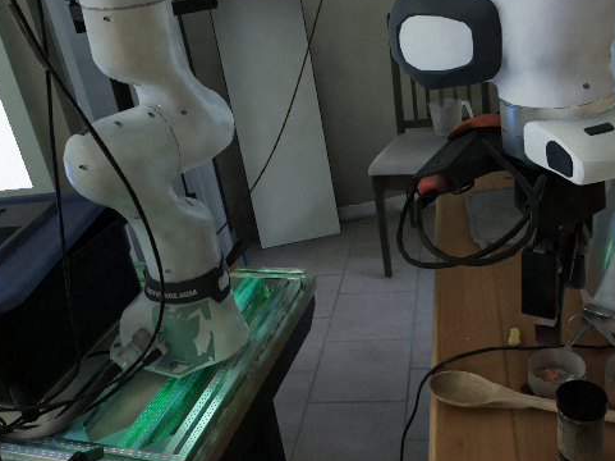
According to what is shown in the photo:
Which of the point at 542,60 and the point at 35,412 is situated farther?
the point at 35,412

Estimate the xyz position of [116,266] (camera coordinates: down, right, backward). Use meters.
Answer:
(0.065, -0.342, -1.203)

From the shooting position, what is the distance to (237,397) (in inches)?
39.44

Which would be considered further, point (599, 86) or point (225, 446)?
point (225, 446)

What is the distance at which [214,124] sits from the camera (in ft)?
3.048

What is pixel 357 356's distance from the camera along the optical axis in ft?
7.454

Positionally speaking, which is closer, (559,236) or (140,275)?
(559,236)

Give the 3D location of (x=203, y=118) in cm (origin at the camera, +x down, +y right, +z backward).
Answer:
(-15.4, -14.2, -91.0)

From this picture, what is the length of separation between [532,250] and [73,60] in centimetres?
168.6

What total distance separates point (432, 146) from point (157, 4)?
1877mm

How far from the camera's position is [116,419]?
39.91 inches

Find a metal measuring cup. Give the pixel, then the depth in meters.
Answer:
(549, 355), 0.757 meters

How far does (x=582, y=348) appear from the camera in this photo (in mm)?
788

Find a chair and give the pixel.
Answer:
[399, 170]

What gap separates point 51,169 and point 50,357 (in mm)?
1012

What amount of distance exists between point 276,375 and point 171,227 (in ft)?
1.204

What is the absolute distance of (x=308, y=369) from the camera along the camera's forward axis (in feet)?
7.400

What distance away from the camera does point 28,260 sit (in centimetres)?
106.9

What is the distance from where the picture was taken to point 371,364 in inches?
87.49

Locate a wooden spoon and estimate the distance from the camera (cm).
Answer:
[464, 384], 74.8 cm
